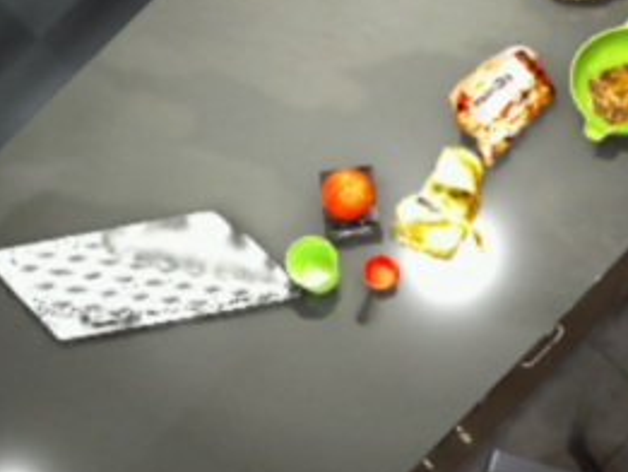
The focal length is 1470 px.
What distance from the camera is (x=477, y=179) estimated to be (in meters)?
2.569

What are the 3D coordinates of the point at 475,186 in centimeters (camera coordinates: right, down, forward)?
(28.0, -8.6, 256.0)

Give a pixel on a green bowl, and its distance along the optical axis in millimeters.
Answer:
(614,44), 2610 millimeters

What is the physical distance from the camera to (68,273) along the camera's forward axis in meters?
2.665

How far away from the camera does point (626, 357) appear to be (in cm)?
342.1

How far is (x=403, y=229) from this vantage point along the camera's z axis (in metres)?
2.585

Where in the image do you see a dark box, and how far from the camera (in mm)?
(342, 203), 2533 mm

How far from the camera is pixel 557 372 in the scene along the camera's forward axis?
3436mm

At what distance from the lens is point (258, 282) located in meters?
2.611

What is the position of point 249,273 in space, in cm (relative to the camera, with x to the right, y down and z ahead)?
(-11.5, 6.6, 261.8)

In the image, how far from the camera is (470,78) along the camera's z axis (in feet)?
8.470

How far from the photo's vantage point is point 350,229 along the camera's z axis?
101.45 inches
